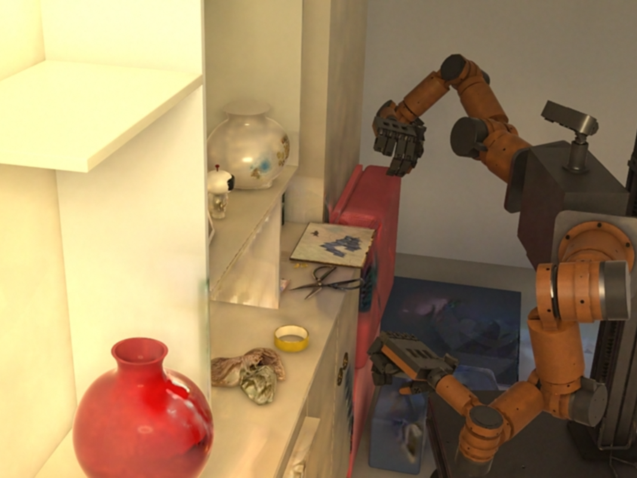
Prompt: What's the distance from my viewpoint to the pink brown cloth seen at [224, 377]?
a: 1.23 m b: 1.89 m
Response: b

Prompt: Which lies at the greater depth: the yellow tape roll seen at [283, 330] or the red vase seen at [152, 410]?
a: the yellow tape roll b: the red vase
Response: a

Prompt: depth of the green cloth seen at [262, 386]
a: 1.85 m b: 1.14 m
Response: a

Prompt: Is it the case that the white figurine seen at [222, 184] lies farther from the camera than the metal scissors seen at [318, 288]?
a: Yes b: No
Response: b

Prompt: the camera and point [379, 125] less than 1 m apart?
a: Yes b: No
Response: b

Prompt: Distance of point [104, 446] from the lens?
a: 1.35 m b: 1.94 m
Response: a

